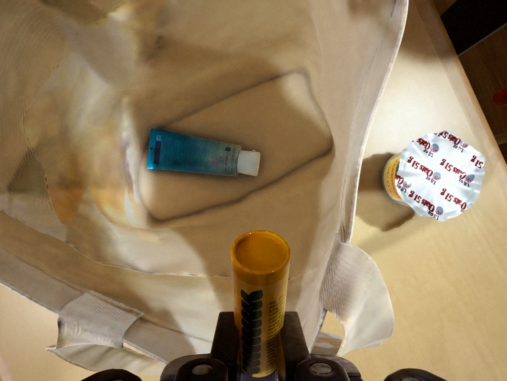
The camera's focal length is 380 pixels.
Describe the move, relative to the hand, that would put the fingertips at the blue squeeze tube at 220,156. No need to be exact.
The move is 0.04 meters to the left, 0.08 meters up and 0.35 meters forward.
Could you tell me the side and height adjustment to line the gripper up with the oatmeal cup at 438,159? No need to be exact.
0.21 meters to the right and 0.07 meters up should do it.
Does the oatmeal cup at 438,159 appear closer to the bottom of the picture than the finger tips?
No.
